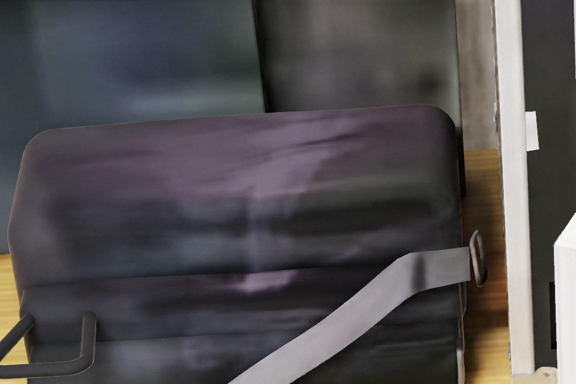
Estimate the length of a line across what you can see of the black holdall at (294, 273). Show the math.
Physical span ≈ 46.4 cm
Edge pixels: (17, 291), (469, 262)
Span in pixels = sqrt((469 - 17)^2 + (291 - 262)^2) = 453 px
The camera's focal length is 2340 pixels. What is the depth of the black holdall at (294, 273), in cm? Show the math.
Distance from the camera = focal length * physical span / span in pixels = 2340 * 46.4 / 453 = 239.7 cm
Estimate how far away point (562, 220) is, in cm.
215.7
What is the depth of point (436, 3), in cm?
248.2
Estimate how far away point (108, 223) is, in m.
2.36
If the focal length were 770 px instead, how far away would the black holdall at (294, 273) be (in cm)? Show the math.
Distance from the camera = focal length * physical span / span in pixels = 770 * 46.4 / 453 = 78.9 cm
